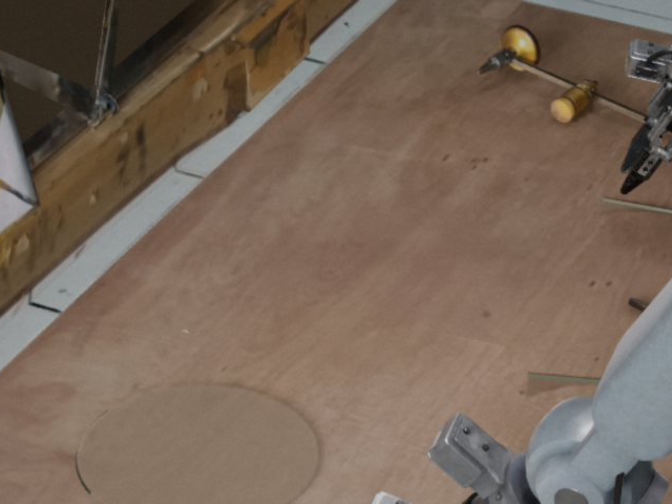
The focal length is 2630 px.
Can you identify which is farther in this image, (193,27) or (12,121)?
(193,27)

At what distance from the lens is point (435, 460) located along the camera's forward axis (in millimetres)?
2014

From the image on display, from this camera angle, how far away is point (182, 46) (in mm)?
2897

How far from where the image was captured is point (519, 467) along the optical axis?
2.023m

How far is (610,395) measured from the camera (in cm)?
188.9

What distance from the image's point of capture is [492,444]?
202.9 centimetres

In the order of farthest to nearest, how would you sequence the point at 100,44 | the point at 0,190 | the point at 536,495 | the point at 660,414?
1. the point at 100,44
2. the point at 0,190
3. the point at 536,495
4. the point at 660,414

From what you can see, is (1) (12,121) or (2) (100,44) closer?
(1) (12,121)

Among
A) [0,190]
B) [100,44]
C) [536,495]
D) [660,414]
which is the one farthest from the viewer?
[100,44]

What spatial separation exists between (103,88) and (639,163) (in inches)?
22.41

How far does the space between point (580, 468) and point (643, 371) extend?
4.67 inches

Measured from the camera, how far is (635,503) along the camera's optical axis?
1978mm

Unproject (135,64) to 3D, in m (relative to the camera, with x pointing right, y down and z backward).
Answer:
(-0.214, -0.201, -2.820)

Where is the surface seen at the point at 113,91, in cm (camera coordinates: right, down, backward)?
(-23.5, -17.0, -278.4)

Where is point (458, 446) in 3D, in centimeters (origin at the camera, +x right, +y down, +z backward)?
(9.3, 14.9, -200.6)

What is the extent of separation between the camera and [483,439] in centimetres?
202.6

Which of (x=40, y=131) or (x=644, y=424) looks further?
(x=40, y=131)

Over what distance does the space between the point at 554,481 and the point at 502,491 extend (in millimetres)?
64

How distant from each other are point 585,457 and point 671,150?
2.806 feet

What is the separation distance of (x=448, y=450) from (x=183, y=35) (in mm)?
1008

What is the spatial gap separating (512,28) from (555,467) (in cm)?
118.7

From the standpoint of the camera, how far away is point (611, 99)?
2.991m

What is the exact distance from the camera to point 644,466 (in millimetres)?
1971
